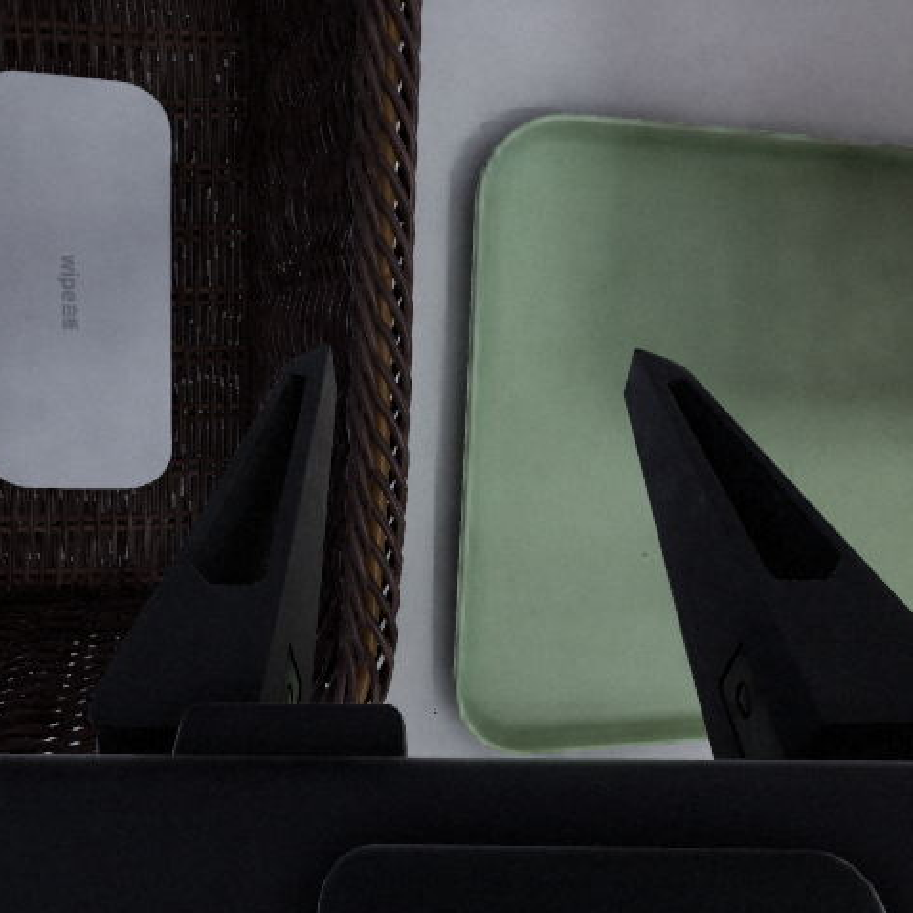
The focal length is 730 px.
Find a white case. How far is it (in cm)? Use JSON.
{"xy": [67, 144], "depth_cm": 22.4}
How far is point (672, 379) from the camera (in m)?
0.112
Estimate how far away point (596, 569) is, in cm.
32.3
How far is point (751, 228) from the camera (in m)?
0.312
